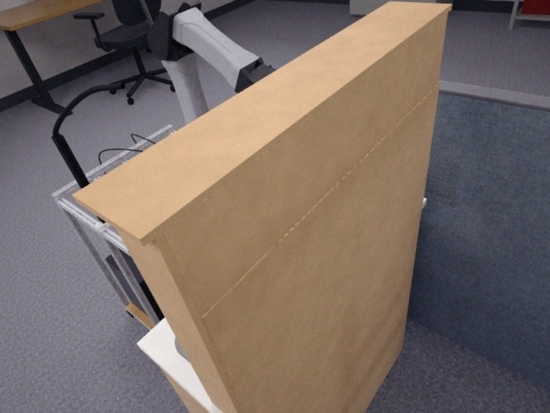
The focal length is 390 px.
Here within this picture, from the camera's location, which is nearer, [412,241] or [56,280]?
[412,241]

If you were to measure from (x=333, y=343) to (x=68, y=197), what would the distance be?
207.5 centimetres

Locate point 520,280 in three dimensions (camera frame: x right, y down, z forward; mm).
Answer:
(630, 190, 1005)

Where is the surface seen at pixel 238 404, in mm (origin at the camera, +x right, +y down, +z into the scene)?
(-51, 270, 536)

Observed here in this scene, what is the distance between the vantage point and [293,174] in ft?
1.480

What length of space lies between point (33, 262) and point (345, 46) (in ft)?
6.346

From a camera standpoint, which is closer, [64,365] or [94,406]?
[94,406]

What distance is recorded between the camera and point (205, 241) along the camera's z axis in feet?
1.221

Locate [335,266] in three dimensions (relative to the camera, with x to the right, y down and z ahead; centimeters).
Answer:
(9.8, 9.7, 63.2)

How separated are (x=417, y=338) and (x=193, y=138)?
121.3 cm

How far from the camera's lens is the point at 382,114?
0.585 metres

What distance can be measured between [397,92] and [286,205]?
282mm

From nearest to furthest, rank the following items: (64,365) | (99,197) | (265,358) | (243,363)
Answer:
(99,197) → (243,363) → (265,358) → (64,365)

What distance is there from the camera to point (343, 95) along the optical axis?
1.571 feet

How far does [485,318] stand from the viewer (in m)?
1.161

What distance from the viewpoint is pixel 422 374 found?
4.117 feet

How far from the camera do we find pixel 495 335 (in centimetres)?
117.3

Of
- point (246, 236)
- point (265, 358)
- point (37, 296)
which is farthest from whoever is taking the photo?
point (37, 296)

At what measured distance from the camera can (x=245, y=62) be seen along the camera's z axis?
0.760 m

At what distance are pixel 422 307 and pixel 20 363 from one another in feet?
4.924

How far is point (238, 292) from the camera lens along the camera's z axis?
44.0 centimetres

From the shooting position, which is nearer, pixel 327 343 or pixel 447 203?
pixel 327 343

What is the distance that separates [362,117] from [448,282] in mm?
830
